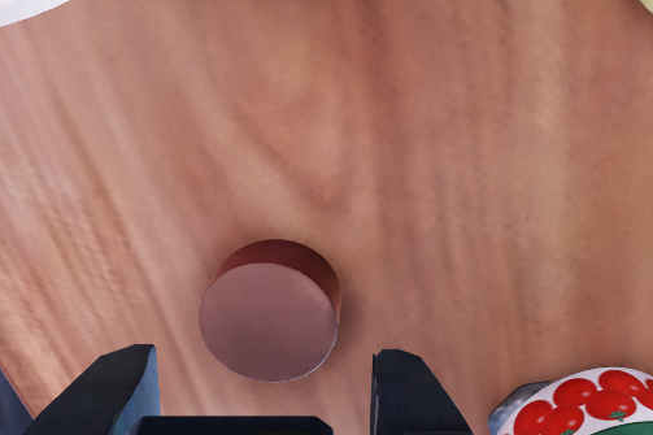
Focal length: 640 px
From the camera, how far is the round block at (265, 335)?
Approximately 190 millimeters
Can you estimate how wide the round block at (265, 335) actually is?
Approximately 40 millimeters
